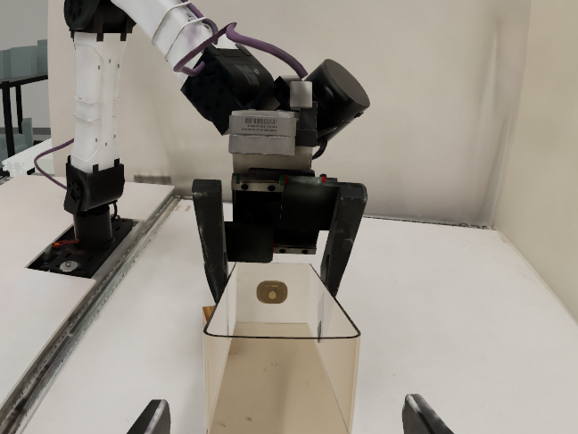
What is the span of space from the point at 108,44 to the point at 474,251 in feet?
2.339

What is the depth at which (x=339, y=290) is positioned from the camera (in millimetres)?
578

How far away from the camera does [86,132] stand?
0.505 metres

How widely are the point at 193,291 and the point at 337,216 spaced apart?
316 millimetres

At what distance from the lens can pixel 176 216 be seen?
29.77 inches

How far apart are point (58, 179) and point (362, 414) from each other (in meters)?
0.855

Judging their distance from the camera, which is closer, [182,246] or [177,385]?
[177,385]

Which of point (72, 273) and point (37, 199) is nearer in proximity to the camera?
point (72, 273)

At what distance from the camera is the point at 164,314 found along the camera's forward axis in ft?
1.600

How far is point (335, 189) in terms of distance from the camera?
29.3 centimetres

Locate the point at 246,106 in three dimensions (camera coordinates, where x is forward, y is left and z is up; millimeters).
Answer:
(361, 38, 101)

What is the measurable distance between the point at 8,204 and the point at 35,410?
58.0cm

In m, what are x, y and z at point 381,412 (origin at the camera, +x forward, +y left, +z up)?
(0.375, -0.095, -0.198)

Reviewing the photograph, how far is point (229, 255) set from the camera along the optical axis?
1.163ft

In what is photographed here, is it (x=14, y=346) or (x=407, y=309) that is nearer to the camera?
(x=14, y=346)

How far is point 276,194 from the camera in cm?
32.5

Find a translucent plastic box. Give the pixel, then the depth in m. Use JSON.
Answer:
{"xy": [256, 406], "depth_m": 0.176}

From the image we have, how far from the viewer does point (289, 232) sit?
36.1 centimetres
